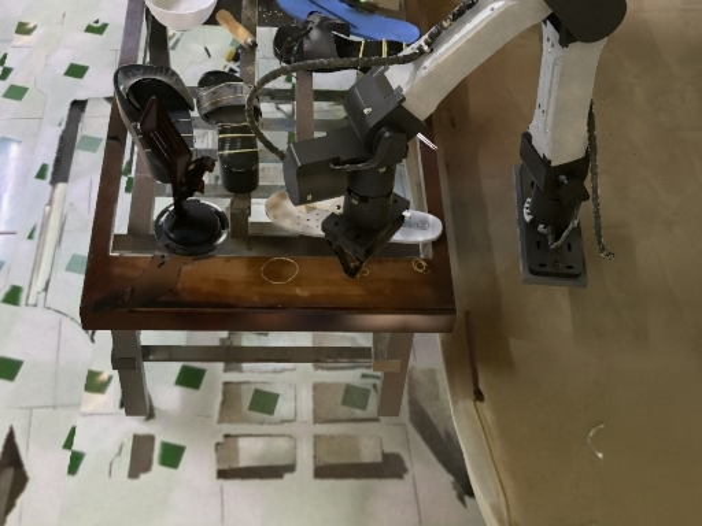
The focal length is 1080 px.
**depth check: pixel (147,133) beyond pixel (309,7)?**
Nope

**what is distance of the black sandal at pixel (231,125) to the camera
Tell me briefly.**
In this image, the depth of the black sandal at pixel (231,125) is roughly 1.50 m.

**Please report the distance between the lens and the wooden handled awl at pixel (235,28). Tell me briefly.**
The distance between the lens and the wooden handled awl at pixel (235,28) is 1.66 m.

**Find out if the black phone stand at pixel (159,134) is farther than 3 m from the camera**
Nope

